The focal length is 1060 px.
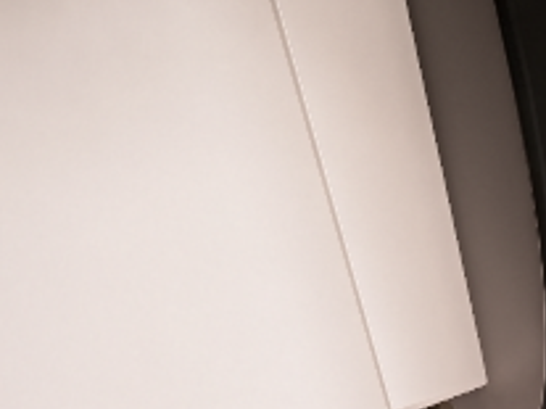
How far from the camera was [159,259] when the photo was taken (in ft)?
0.913

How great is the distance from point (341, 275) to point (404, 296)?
0.070 feet

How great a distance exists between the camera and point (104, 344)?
0.942 ft

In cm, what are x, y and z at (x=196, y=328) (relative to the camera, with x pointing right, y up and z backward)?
(-2.1, -3.4, -29.1)

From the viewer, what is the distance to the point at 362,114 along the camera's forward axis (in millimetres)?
271

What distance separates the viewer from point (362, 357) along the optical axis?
30.9 centimetres

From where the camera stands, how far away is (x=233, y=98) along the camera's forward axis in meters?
0.261

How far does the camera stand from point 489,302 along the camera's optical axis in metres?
0.283

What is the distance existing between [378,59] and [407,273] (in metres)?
0.066

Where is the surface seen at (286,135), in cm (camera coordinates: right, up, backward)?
(0.3, 1.7, -26.9)

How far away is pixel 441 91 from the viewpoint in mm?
254

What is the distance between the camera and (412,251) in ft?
0.967

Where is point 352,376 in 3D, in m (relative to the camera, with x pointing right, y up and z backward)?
(0.023, -0.050, -0.311)

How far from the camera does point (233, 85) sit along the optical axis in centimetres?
25.9
